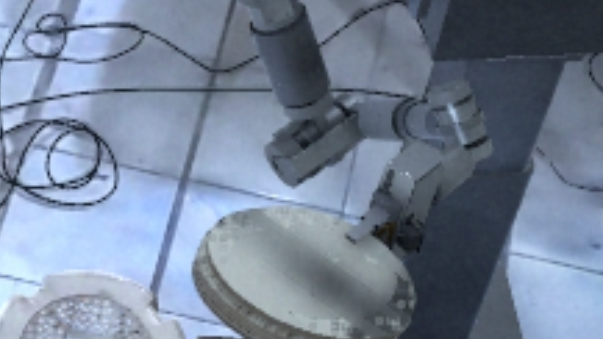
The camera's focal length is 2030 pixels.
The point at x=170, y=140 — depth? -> ~3.93 m
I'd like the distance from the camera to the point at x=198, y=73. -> ~4.03 m
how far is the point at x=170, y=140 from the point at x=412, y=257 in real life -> ~0.85 m
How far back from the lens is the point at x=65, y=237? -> ~3.76 m
